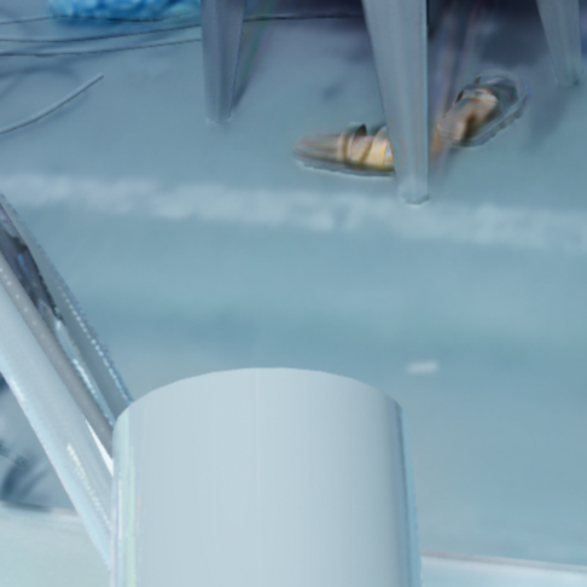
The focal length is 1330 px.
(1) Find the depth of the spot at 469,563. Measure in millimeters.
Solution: From where the picture was taken, the spot at 469,563 is about 1065 mm away.
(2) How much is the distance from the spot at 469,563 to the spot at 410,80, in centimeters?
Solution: The vector from the spot at 469,563 to the spot at 410,80 has a length of 87.4 cm.
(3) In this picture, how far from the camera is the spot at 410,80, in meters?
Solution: The range from the camera to the spot at 410,80 is 1.787 m.
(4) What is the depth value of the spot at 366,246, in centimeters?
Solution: Along the camera's viewing axis, the spot at 366,246 is 182.5 cm out.
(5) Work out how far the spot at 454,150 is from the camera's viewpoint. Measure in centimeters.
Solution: Seen from the camera, the spot at 454,150 lies at a depth of 199.5 cm.
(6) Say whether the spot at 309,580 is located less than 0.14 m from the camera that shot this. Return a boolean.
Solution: True
